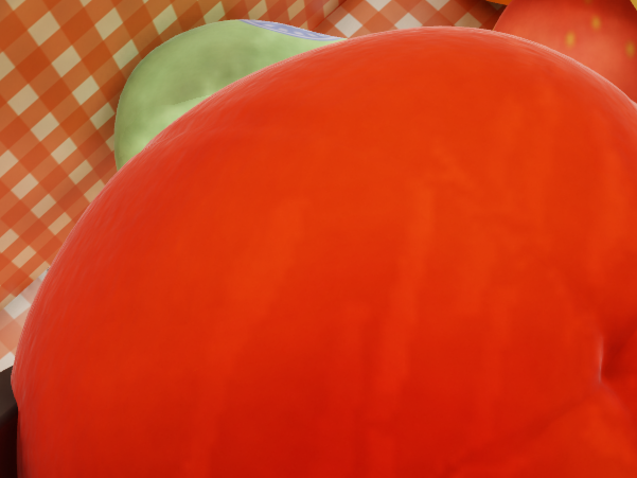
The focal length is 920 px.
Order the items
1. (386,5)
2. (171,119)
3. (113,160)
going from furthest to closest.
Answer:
(386,5)
(113,160)
(171,119)

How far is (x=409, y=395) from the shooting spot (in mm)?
64

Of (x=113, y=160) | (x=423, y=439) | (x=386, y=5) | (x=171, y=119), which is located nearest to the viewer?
(x=423, y=439)

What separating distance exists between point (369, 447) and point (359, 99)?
0.098 feet

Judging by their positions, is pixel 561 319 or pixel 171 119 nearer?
pixel 561 319

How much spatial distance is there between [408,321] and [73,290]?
3.7 centimetres

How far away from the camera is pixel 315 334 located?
6.6 centimetres

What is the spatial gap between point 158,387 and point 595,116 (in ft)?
0.138

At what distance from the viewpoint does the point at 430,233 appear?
0.221 feet

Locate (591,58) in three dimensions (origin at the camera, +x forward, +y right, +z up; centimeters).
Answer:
(18.7, 5.5, 3.6)

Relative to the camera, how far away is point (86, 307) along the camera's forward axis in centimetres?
8.3

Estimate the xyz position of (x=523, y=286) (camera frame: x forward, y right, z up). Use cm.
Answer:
(6.6, 1.5, -0.3)

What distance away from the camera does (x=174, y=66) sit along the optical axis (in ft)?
0.562

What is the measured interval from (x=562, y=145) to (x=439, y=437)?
0.026 metres

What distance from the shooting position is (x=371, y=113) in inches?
2.99

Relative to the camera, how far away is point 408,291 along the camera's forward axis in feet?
0.216

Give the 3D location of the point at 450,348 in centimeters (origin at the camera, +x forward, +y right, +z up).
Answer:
(6.4, 0.9, -0.8)

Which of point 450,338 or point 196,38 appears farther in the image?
point 196,38

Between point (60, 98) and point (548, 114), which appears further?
point (60, 98)

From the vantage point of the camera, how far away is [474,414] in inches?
2.50

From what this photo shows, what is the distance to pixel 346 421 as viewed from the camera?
0.211 ft
